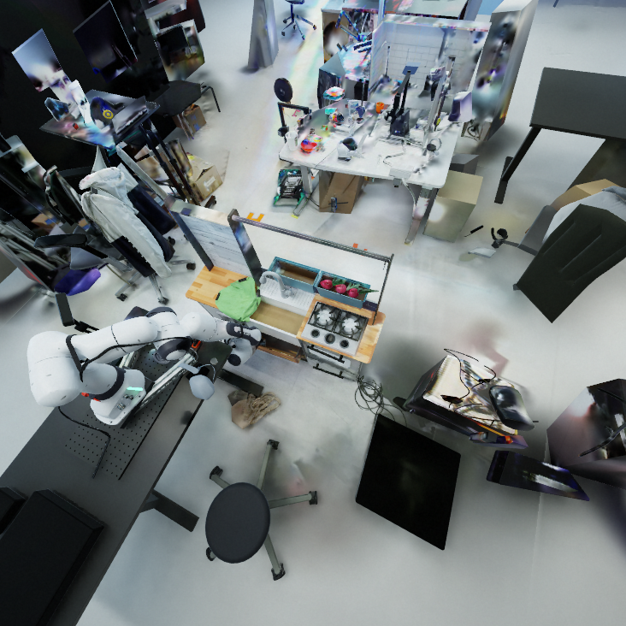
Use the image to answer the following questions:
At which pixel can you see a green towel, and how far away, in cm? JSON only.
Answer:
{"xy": [241, 292], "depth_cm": 155.2}

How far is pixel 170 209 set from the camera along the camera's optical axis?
1.24 meters

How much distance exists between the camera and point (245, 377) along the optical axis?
1936mm

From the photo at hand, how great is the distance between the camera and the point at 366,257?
7.469 ft

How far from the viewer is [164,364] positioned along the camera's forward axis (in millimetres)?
1263

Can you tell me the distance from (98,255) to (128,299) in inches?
26.07

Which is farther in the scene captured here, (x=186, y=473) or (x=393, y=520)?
(x=186, y=473)

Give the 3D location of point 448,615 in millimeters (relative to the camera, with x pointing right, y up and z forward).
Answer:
(666, -1480, 1329)

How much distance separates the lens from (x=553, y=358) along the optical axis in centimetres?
178.7

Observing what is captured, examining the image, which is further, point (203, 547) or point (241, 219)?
point (203, 547)

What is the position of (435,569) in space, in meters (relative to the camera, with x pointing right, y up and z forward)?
(0.637, -1.326, 1.405)

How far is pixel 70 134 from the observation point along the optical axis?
174.2 centimetres

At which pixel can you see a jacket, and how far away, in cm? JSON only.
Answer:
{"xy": [132, 241], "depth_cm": 166.7}

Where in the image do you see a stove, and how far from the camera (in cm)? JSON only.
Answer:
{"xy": [354, 331], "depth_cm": 138.7}

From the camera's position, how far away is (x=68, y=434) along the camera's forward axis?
1180mm

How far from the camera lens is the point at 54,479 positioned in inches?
43.71

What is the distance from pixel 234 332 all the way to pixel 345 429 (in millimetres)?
1002

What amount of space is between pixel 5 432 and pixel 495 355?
11.248ft

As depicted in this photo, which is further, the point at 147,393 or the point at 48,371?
the point at 147,393

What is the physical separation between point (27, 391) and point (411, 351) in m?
2.82

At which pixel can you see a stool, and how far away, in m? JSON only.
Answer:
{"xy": [245, 514], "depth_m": 1.245}
